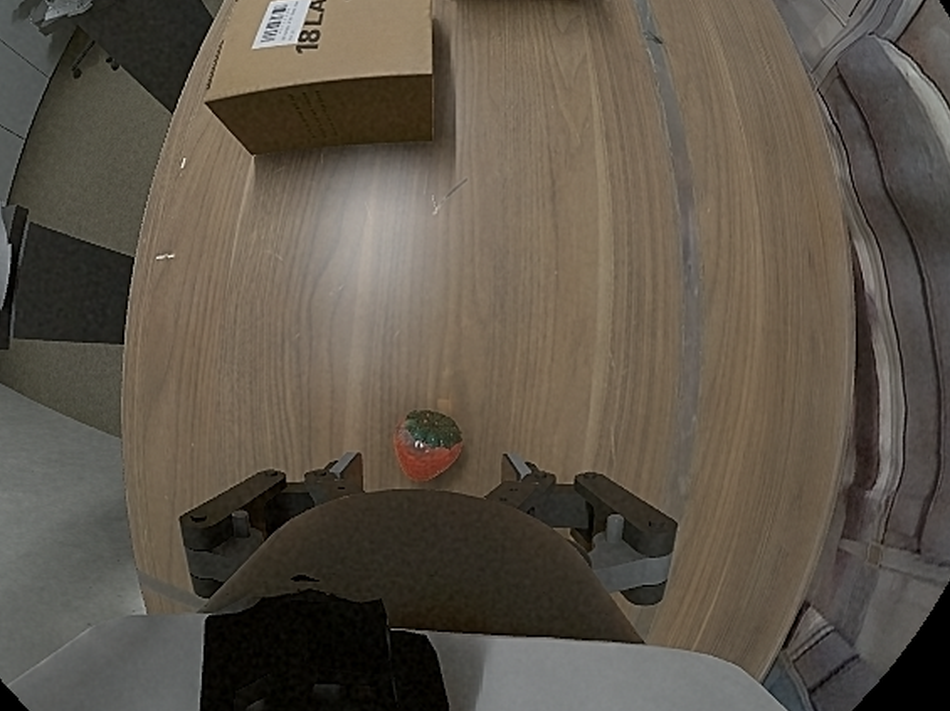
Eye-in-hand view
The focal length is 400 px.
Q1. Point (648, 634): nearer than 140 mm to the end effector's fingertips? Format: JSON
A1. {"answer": false}

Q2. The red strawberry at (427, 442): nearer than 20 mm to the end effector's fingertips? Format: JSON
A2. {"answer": false}

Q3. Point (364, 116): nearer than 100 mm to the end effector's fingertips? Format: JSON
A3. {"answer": false}

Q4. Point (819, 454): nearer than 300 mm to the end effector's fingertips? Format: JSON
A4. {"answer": false}

